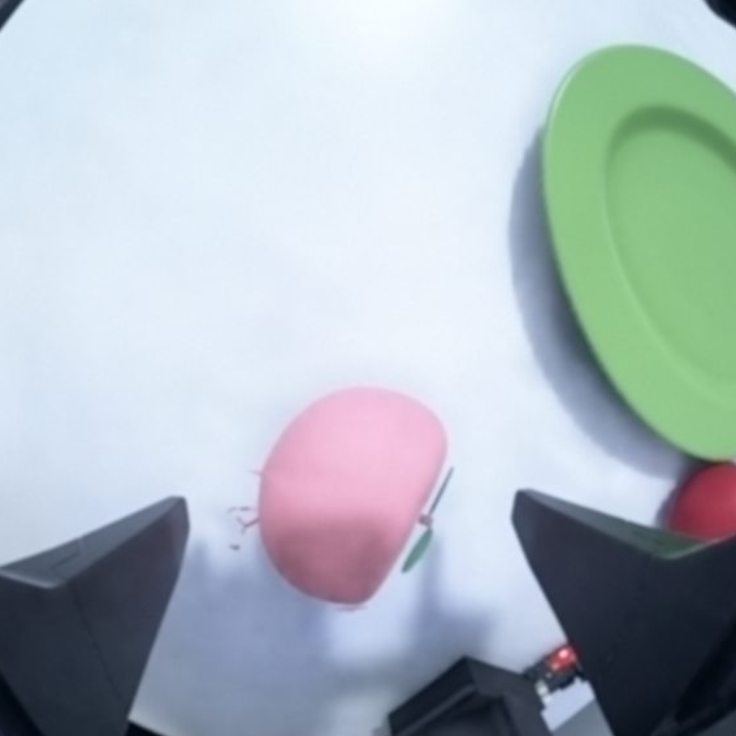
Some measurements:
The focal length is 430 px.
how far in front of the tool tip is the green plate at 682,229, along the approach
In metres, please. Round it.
0.04 metres from the fingertips.
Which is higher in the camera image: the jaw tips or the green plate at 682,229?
In the camera image, the green plate at 682,229 appears higher than the jaw tips.
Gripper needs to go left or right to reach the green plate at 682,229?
Easy: right.
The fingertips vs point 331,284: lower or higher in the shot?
In the shot, the fingertips appear lower than point 331,284.
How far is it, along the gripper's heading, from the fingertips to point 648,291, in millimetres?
Roughly 37 millimetres ahead of the tips.
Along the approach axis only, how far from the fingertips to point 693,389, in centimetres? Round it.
Approx. 3 centimetres.
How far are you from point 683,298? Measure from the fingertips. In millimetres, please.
160 millimetres from the fingertips.
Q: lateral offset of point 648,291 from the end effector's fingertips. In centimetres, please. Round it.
12 centimetres right.
